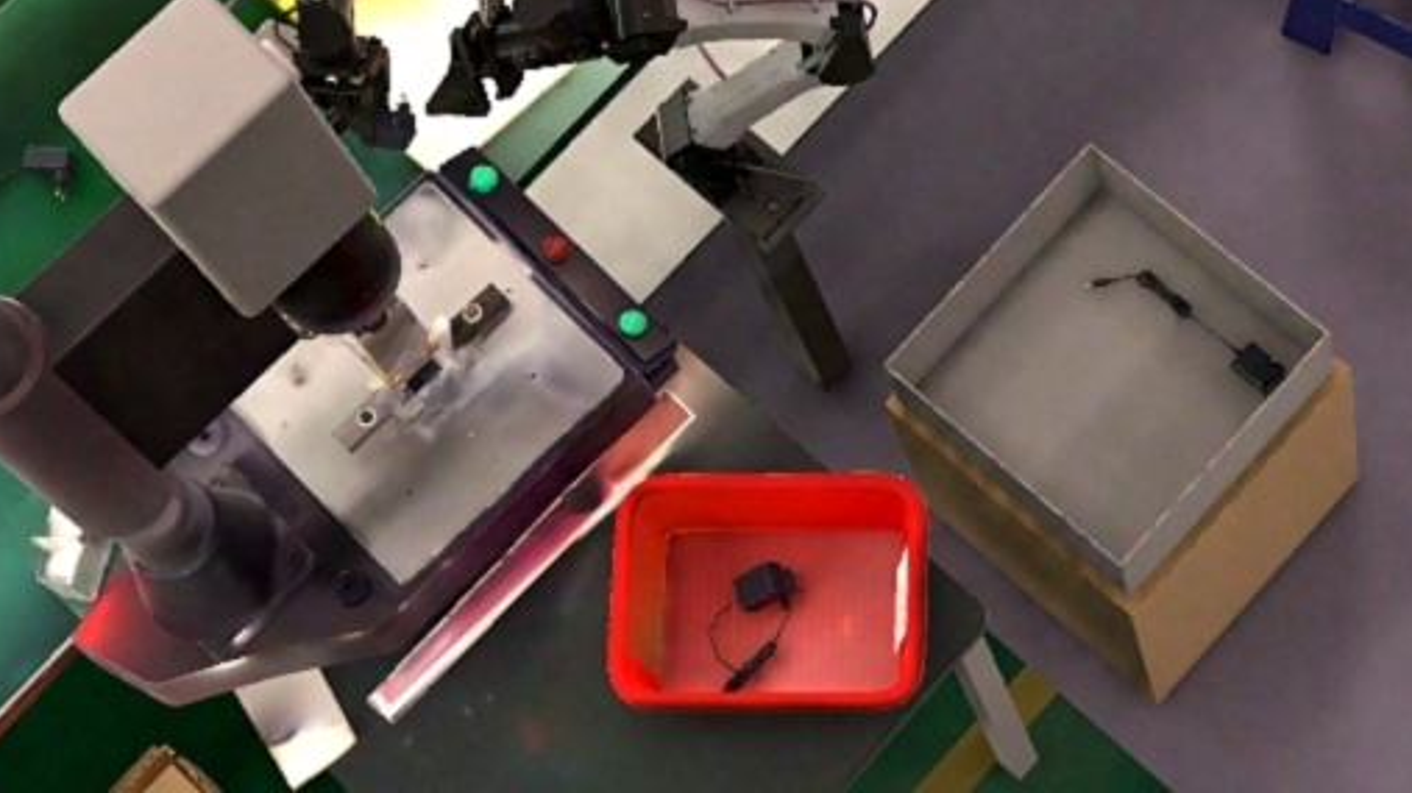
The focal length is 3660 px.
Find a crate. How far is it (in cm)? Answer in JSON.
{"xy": [1115, 365], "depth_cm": 442.2}
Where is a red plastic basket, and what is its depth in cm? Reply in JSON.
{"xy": [848, 635], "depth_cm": 402.8}
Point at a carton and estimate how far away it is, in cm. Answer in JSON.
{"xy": [1304, 488], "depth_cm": 458.2}
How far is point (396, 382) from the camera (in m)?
3.997
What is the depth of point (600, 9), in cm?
387.5
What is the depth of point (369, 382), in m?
4.142
